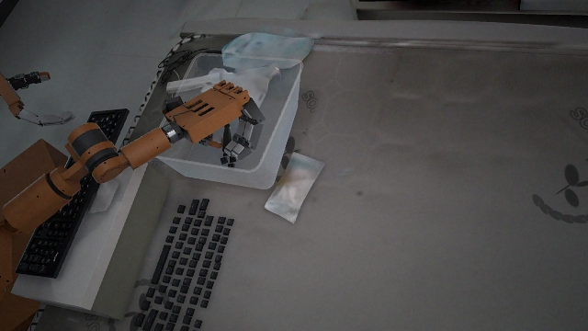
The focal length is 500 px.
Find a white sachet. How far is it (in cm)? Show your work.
Pixel: (291, 201)
Edges: (279, 215), (309, 157)
Size in the image = √((309 − 279)² + (215 − 157)²) = 65 px
Actual size ≈ 15.3 cm
Depth = focal length × actual size / size in the image = 500 × 15.3 / 65 = 117.7 cm
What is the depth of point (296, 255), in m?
1.057
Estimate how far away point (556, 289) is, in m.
0.880
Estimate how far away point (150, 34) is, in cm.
228.8
